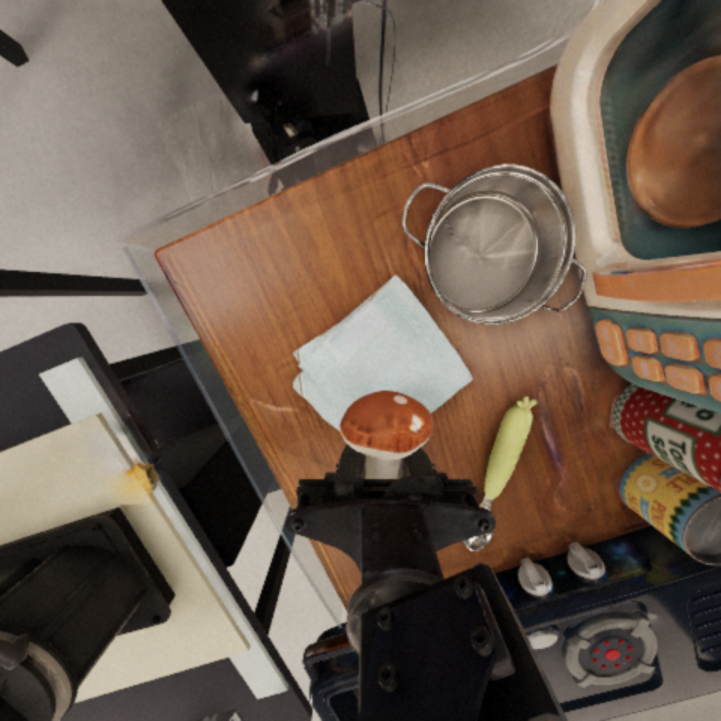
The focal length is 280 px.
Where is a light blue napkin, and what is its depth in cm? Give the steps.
Pixel: (419, 368)
Edge pixels: (319, 414), (437, 326)
Span in pixels = √((437 - 319)² + (414 - 326)²) = 147 px
True span ≈ 12.4 cm
Distance = focal length · true span / span in pixels = 280 · 12.4 / 147 = 23.6 cm
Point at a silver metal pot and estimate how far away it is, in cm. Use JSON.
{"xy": [506, 217], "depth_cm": 21.2}
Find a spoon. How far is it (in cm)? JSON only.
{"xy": [499, 467], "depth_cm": 24.4}
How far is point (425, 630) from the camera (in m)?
0.07
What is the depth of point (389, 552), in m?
0.11
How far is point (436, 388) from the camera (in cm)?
23.5
